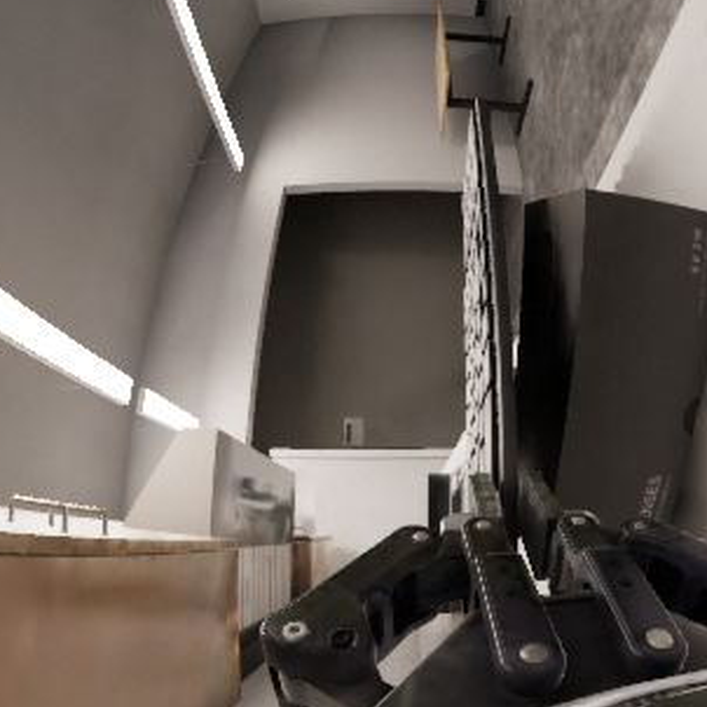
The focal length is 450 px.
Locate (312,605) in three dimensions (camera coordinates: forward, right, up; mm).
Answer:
(85, -10, -52)

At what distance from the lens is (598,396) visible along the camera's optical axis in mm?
178

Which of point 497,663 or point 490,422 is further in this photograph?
point 490,422

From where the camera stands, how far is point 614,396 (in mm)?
177

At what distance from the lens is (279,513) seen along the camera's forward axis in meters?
1.45

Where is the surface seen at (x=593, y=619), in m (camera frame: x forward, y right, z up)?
(0.073, 0.049, -0.055)

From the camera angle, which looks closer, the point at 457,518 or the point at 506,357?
the point at 457,518

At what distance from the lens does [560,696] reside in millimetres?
54

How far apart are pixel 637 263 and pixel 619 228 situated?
17 mm

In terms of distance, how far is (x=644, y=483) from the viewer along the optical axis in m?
0.18

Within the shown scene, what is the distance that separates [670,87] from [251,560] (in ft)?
4.14

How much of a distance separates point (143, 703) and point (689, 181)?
0.75m

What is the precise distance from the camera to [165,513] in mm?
899

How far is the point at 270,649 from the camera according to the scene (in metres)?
0.07

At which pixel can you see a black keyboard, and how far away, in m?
[495, 457], 0.165 m

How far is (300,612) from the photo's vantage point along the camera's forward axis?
0.08 meters

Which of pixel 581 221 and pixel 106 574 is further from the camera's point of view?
pixel 106 574

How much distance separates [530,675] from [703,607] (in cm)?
7.8
